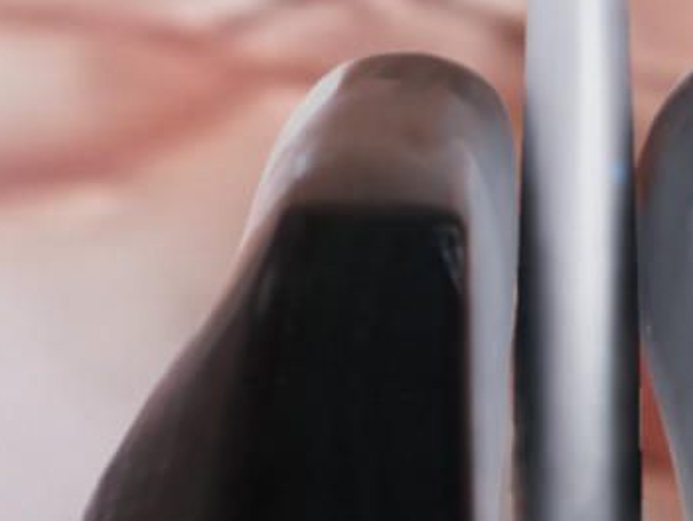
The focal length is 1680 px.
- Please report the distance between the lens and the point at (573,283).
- about 10.0 centimetres
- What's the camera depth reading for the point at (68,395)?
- about 15.5 centimetres
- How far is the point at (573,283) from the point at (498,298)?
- about 1.0 centimetres
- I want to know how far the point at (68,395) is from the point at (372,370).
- about 9.2 centimetres
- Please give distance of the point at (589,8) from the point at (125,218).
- about 6.8 centimetres
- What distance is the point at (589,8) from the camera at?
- about 10.3 centimetres
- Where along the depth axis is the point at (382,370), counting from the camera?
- about 6.7 centimetres
